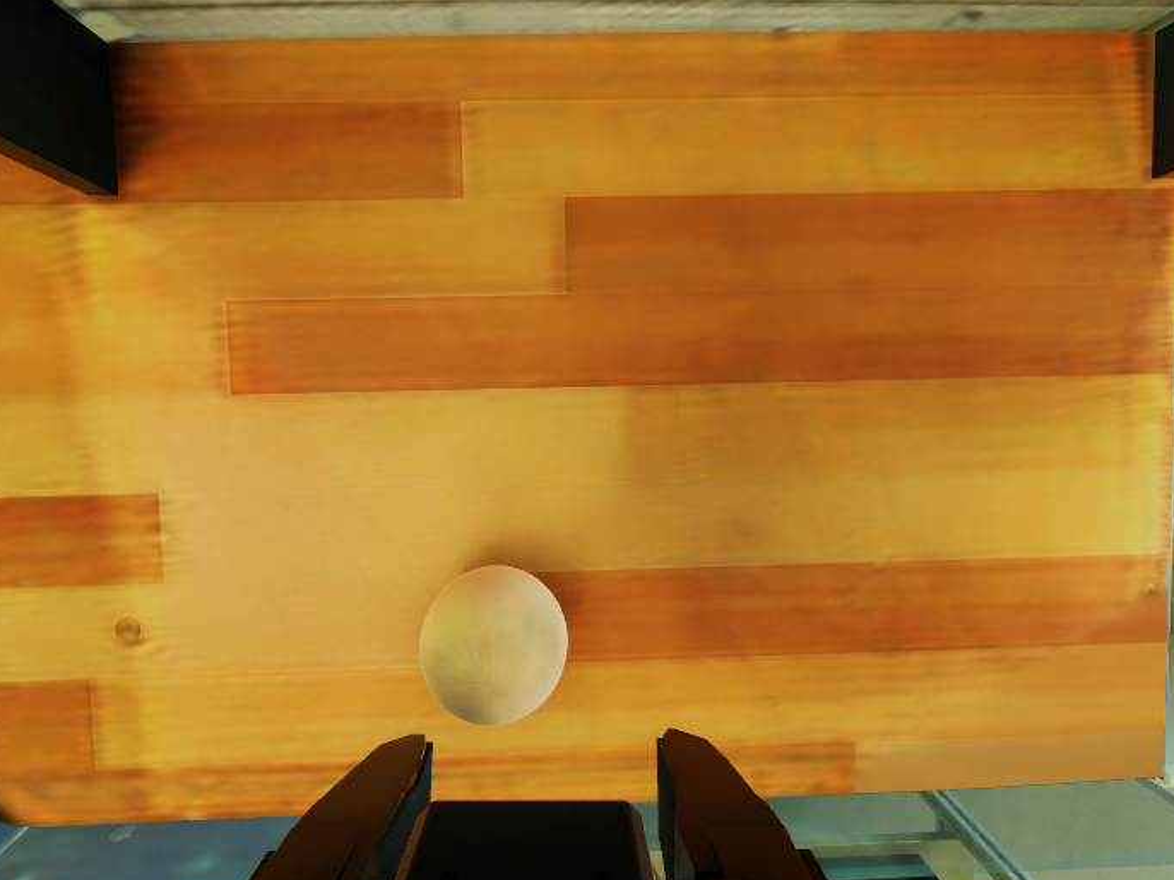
> open gripper how much for the pale wooden ball? Reply in plain English.
About 40 mm across.
